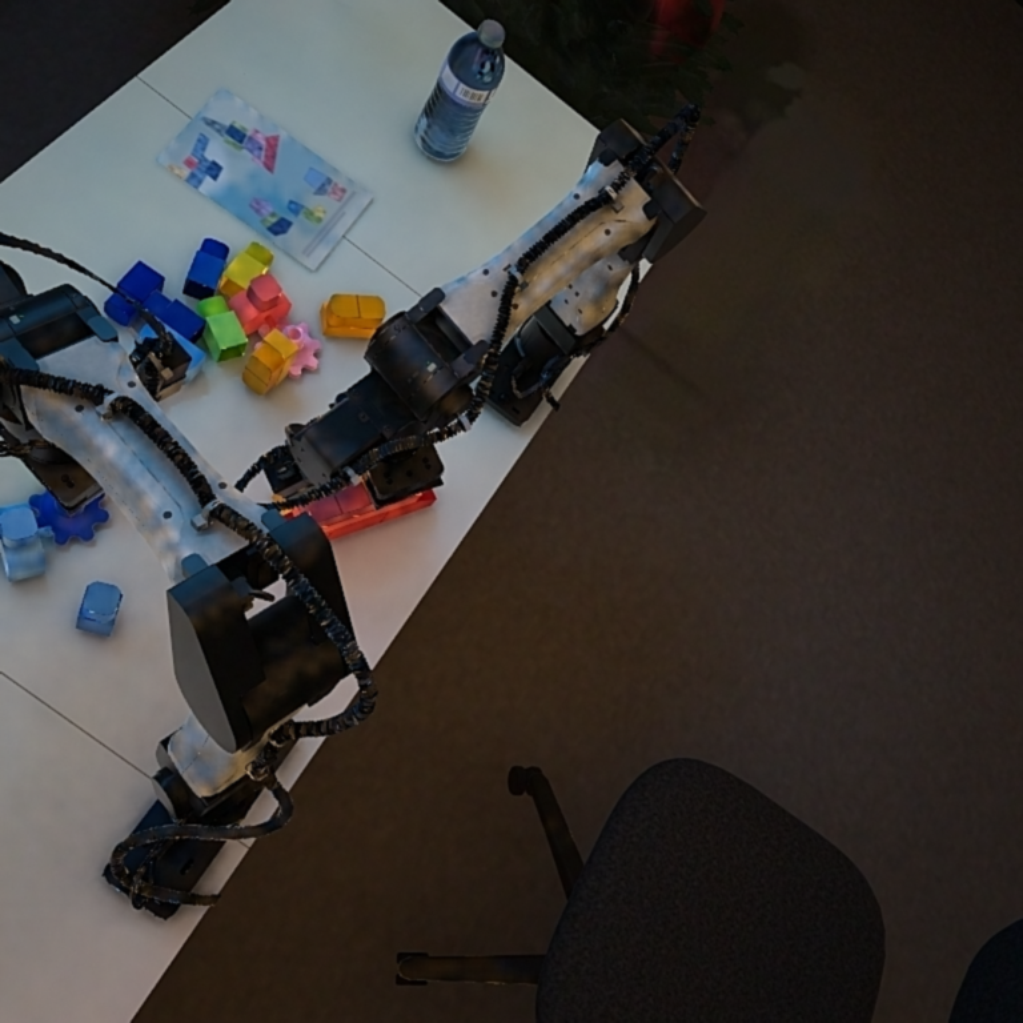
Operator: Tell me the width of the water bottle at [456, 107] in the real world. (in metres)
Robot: About 0.062 m
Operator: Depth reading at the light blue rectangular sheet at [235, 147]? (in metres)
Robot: About 1.271 m
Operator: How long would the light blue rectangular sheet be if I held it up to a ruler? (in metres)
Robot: About 0.207 m
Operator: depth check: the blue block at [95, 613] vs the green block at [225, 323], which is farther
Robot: The green block
